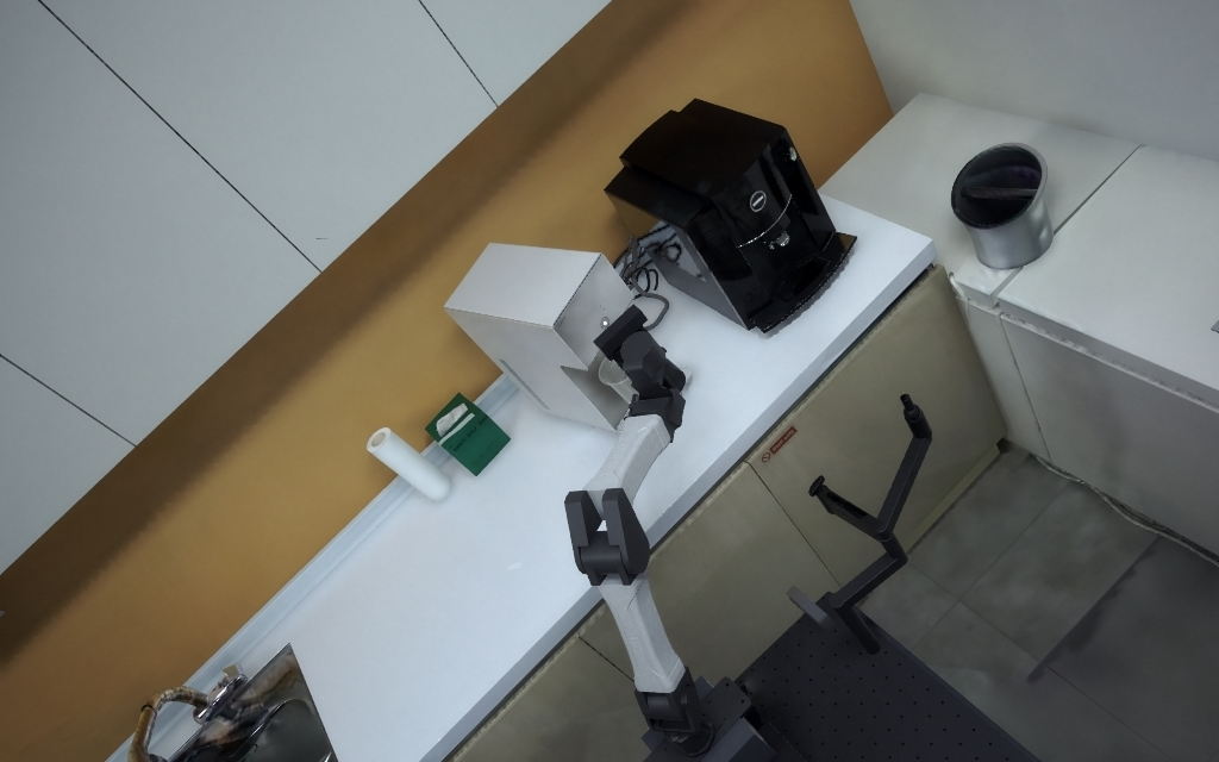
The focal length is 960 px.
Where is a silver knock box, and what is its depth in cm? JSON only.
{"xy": [1013, 205], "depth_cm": 196.4}
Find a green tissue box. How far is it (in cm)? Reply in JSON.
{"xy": [470, 442], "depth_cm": 210.6}
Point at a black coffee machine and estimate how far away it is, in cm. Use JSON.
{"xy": [704, 185], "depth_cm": 179.5}
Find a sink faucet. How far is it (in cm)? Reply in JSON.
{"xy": [205, 704], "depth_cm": 204.2}
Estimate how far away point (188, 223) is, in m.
1.464
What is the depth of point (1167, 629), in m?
2.059
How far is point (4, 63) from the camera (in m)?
1.266
